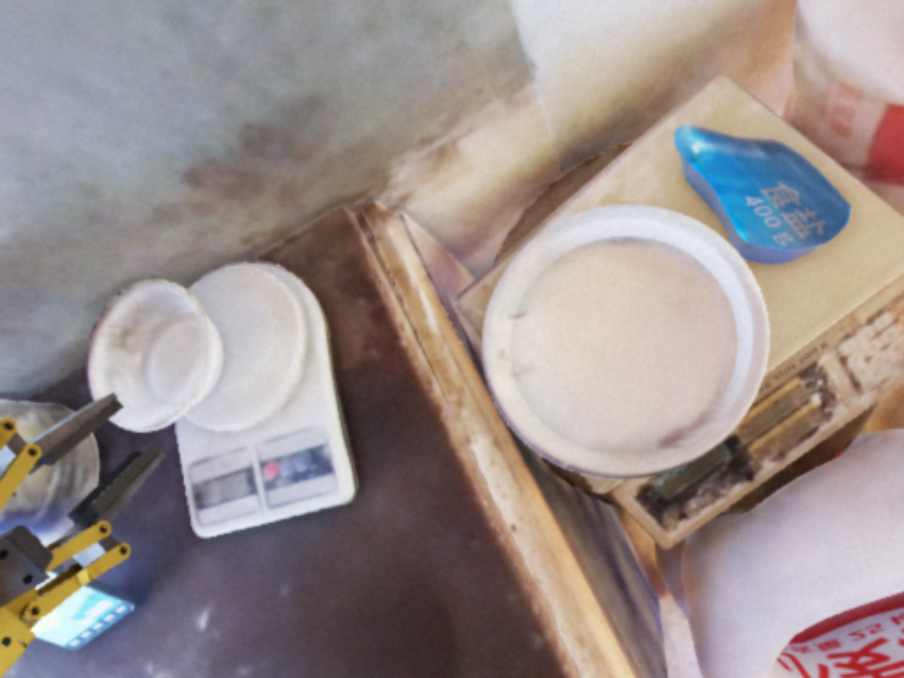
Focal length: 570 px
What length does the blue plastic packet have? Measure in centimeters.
11.0 cm.
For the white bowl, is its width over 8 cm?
Yes.
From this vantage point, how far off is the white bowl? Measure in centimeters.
43.3 cm.
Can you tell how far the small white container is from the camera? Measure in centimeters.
48.6 cm.
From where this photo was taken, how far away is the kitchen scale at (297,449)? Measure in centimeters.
45.6 cm.
